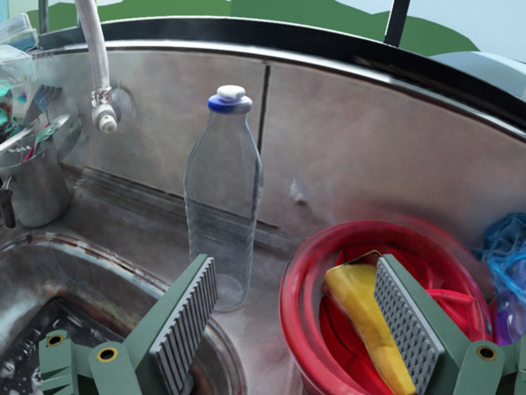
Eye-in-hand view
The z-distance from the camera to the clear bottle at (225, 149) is 0.183 metres.
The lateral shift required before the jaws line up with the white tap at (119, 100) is 0.212 metres to the left.
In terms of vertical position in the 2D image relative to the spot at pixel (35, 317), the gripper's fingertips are further up.
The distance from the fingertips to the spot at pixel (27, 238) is 0.431 metres.
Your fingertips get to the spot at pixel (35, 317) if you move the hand 0.389 metres to the left, 0.160 metres down and 0.112 metres forward.
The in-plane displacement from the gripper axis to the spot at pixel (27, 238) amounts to 0.400 metres to the left and 0.049 metres down.
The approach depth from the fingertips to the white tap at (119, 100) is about 0.188 metres.
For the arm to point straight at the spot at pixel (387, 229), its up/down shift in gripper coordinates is 0.018 metres down.
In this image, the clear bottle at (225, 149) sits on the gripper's left.
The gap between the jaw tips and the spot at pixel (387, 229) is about 0.149 metres.
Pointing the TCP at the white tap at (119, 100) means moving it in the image up.
